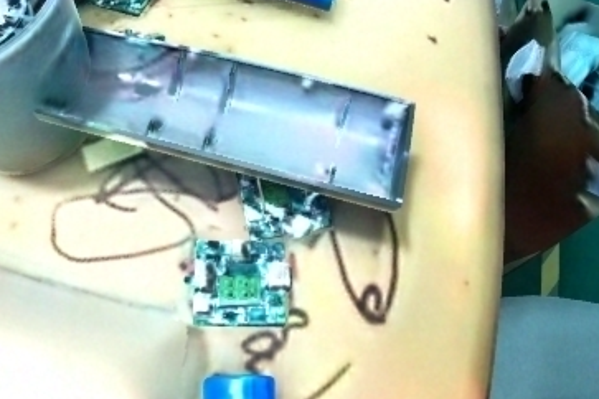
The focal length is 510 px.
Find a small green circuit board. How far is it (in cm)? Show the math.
Position in the image: (258, 274)
Edge pixels: (185, 282), (291, 284)
Apparent size = sqrt((291 - 185)**2 + (284 - 282)**2) = 106 px
True size ~ 2.9 cm
Distance from the camera = focal length * true size / apparent size = 510 * 2.9 / 106 = 14.0 cm
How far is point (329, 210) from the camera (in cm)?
15.2
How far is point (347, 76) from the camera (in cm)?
17.4
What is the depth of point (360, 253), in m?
0.145
